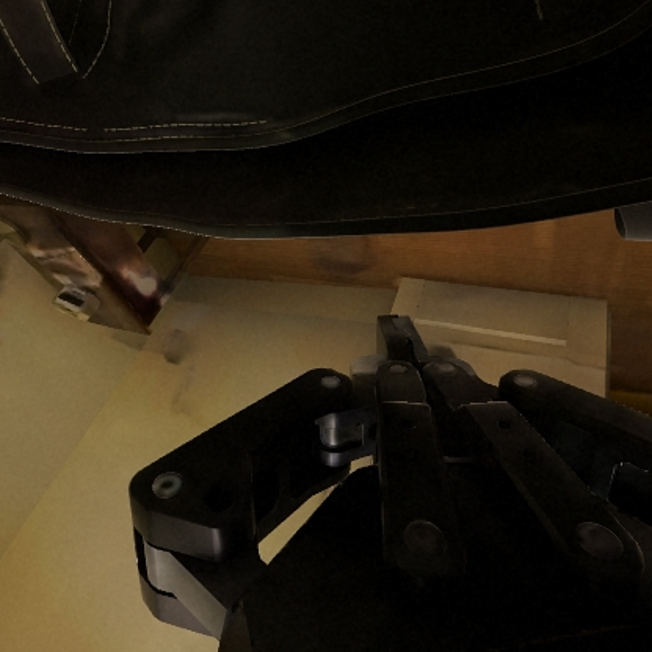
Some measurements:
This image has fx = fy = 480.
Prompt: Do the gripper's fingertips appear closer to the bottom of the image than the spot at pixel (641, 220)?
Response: yes

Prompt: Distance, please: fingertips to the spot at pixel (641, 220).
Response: 0.112 metres

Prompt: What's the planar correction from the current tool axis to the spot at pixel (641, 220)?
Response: right: 0.101 metres, up: 0.039 metres

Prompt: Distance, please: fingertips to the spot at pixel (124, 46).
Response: 0.204 metres

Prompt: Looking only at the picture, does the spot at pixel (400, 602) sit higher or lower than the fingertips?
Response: lower

